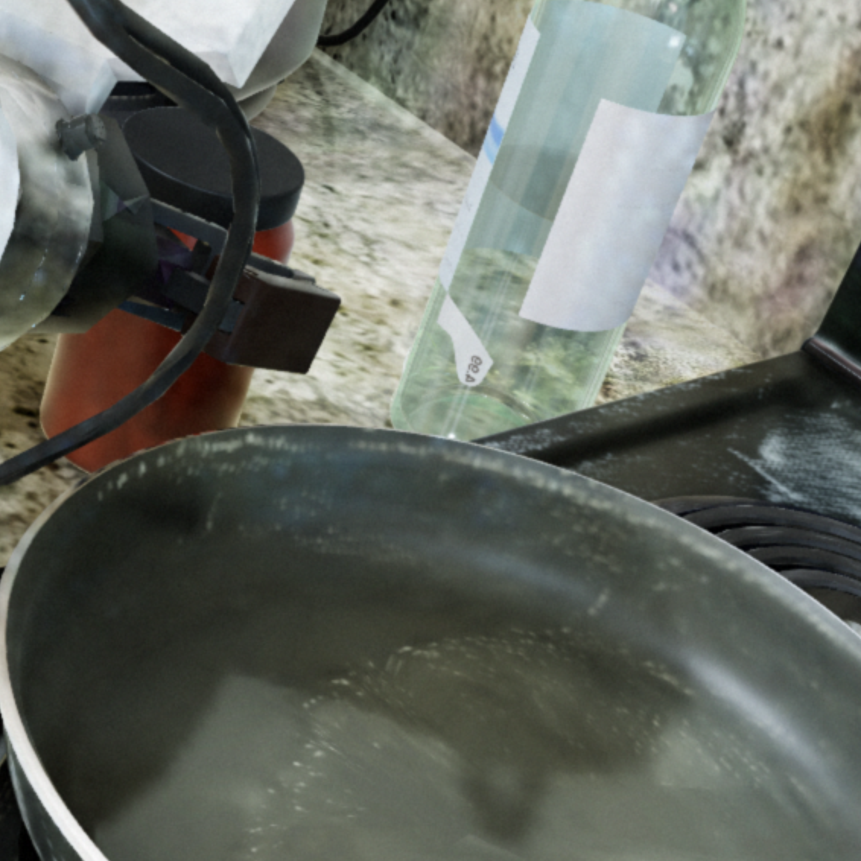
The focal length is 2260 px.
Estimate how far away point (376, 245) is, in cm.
104.1
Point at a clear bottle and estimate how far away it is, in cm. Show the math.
Position in the image: (563, 171)
Endpoints: (485, 139), (675, 207)
Span in pixels = √((675 - 485)² + (207 - 139)²) = 202 px
True span ≈ 7.4 cm
Distance from the camera = focal length × true span / span in pixels = 2260 × 7.4 / 202 = 82.8 cm
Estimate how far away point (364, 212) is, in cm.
106.7
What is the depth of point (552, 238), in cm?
82.1
